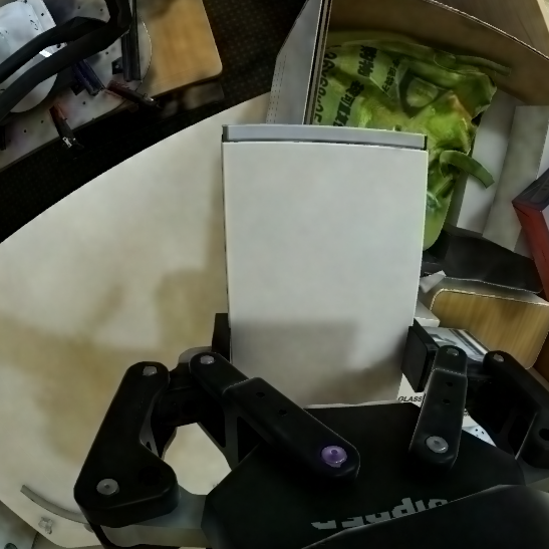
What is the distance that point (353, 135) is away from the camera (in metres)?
0.121

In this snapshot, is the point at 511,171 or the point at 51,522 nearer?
the point at 511,171

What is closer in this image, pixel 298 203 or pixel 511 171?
pixel 298 203

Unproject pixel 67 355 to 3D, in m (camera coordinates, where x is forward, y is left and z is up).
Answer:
(0.508, 0.331, -0.124)

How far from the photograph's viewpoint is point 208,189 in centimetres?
45.2

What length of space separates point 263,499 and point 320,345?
85mm

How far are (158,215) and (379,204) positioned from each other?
380 mm

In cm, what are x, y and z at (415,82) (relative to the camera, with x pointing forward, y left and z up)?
(24.9, -11.1, 15.4)

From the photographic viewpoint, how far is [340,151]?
12.2cm

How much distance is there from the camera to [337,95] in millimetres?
259

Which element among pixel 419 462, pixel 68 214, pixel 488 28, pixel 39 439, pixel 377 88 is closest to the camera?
pixel 419 462

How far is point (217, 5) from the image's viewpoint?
1102 millimetres

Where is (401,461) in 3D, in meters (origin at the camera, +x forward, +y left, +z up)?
(0.075, -0.031, -0.044)

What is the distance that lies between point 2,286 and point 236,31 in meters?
1.184

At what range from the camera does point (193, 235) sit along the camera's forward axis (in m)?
0.470

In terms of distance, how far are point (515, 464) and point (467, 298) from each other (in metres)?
0.306

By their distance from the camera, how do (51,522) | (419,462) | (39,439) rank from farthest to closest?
1. (51,522)
2. (39,439)
3. (419,462)

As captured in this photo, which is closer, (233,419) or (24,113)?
(233,419)

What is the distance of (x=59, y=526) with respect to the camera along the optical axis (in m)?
0.668

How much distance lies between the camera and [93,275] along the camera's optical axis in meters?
0.471

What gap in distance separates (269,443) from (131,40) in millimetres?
649

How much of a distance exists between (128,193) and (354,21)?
337mm

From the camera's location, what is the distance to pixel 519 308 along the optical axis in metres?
0.357
